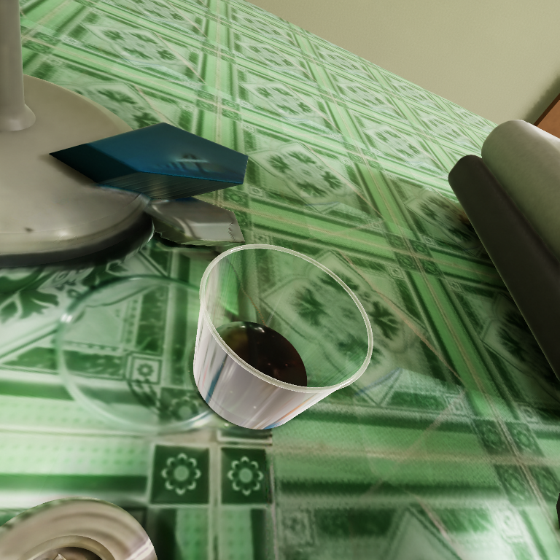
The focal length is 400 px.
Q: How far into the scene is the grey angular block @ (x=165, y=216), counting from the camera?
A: 38.3 cm.
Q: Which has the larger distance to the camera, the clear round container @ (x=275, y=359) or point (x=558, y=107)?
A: Point (x=558, y=107).
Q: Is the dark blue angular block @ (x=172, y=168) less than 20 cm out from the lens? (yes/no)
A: No.
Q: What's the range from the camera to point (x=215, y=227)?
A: 40.2 cm.
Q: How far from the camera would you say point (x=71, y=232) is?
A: 30.9 cm.
